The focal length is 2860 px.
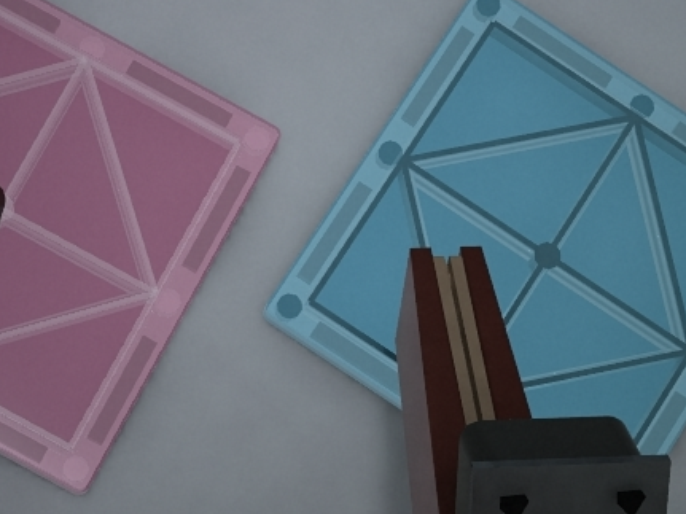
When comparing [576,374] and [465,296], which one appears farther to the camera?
[576,374]

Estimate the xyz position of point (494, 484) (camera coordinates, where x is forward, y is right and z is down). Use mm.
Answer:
(382, 20, 30)

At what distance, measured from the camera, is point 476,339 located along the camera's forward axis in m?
0.46

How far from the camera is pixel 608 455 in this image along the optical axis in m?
0.39

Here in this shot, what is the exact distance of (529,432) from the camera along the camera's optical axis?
1.297ft

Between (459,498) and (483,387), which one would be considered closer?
(459,498)

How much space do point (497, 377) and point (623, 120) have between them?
89 millimetres

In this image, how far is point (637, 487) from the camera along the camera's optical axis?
1.266 ft

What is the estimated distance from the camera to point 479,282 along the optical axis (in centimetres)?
46.3

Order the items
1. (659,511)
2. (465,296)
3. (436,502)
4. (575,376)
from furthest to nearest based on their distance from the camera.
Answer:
(575,376) → (465,296) → (436,502) → (659,511)

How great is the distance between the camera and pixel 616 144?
522mm

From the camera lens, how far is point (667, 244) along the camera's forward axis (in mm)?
520

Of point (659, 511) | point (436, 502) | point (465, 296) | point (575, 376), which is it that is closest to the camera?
point (659, 511)

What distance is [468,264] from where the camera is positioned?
0.47m

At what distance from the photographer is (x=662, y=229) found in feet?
1.71

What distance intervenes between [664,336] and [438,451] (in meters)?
0.09

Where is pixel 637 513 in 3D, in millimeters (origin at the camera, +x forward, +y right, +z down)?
(388, 40, 35)

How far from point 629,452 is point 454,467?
0.05 meters

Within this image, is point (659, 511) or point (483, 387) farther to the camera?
point (483, 387)

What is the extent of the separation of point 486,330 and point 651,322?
0.07 meters

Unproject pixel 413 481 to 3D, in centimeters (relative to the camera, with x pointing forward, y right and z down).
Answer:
(45.9, 1.1, 3.6)

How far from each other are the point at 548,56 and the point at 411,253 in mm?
72
